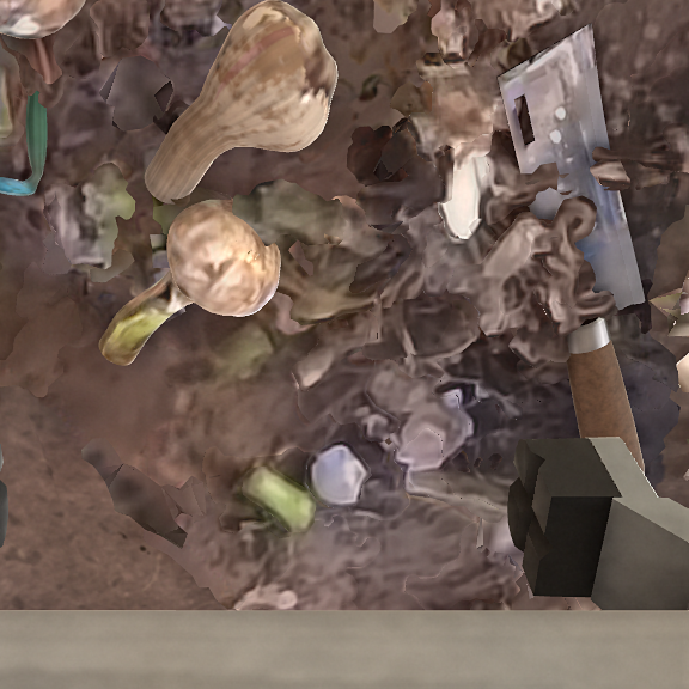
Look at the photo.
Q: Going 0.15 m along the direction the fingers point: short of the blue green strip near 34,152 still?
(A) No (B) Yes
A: B
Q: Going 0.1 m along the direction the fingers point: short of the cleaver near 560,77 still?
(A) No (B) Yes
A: B
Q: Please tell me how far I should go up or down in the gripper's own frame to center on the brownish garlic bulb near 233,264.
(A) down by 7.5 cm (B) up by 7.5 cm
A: A
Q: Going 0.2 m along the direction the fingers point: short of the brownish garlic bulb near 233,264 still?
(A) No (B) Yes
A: B
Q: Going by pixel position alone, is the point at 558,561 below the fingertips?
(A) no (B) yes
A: B
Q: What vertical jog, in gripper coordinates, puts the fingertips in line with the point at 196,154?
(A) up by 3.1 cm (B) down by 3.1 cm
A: B
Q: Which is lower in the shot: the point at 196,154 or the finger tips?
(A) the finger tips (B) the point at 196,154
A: A
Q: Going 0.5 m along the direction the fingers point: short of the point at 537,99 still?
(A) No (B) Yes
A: A
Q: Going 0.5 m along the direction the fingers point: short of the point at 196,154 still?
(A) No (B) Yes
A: A
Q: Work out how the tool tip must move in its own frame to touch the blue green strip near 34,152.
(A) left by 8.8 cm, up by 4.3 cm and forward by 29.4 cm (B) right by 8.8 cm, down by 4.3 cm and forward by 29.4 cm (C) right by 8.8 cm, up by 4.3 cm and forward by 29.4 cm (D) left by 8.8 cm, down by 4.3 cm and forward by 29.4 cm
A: D
